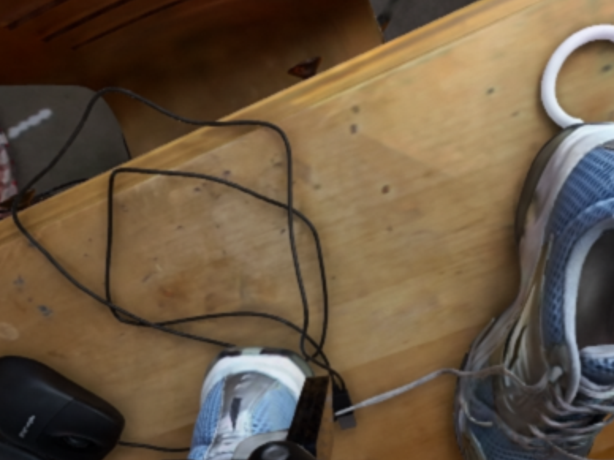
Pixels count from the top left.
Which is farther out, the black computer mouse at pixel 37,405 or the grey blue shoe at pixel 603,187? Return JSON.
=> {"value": "black computer mouse"}
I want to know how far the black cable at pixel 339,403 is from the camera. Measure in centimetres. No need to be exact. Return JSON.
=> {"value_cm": 39}
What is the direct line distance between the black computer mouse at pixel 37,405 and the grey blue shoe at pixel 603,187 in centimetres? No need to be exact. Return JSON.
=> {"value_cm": 39}
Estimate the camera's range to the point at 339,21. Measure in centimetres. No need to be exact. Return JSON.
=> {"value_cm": 63}
